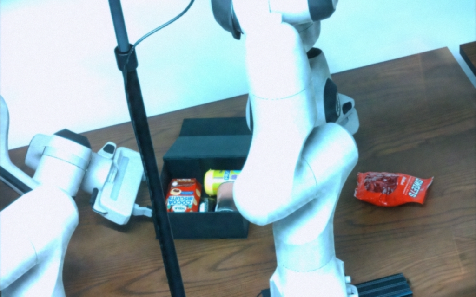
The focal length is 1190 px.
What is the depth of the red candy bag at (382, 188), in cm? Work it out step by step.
Real span ≈ 15.6 cm
Edge pixels: (356, 186), (427, 192)
Span in the image = √((427 − 356)² + (192 − 186)²) = 71 px
Distance from the camera = focal length × real span / span in the image = 1190 × 15.6 / 71 = 261.5 cm
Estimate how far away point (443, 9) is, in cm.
302.1
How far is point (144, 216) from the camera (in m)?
2.649
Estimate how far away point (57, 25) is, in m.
2.802
